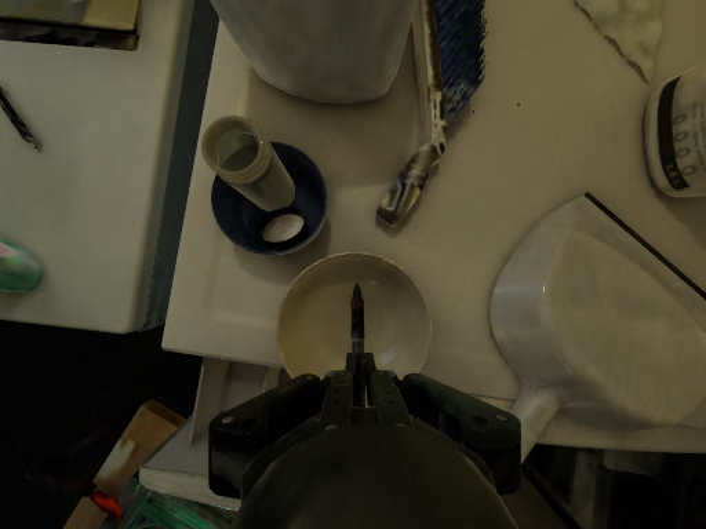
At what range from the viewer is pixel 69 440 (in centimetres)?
125.8

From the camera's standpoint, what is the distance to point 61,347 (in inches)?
49.83

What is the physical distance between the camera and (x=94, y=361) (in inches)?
49.96

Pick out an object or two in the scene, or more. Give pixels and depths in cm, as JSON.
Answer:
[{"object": "translucent jar", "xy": [273, 188], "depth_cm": 22.2}, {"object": "jar lid", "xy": [283, 232], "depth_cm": 26.5}, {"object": "blue brush", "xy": [437, 68], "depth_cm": 26.3}, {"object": "black pen", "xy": [18, 124], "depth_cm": 34.5}, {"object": "white dustpan", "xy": [621, 309], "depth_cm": 26.1}]

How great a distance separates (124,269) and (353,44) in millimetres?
400

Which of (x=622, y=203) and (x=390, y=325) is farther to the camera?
(x=622, y=203)

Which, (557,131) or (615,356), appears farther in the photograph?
(557,131)

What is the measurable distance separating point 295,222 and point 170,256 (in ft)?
0.920

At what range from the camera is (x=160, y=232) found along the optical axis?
0.389 metres

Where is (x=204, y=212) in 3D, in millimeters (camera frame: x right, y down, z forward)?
(-165, -58, 284)

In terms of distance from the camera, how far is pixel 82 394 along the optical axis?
49.76 inches

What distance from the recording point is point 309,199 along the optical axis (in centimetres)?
28.7

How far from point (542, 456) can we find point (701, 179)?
1.246 metres

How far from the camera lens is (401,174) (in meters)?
0.271

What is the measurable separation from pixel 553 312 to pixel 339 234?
228mm

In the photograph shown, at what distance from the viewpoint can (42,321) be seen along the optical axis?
1.157 feet

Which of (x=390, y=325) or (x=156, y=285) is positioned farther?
(x=156, y=285)

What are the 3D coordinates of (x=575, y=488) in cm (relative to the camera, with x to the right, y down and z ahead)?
(76.7, 77.2, 87.7)
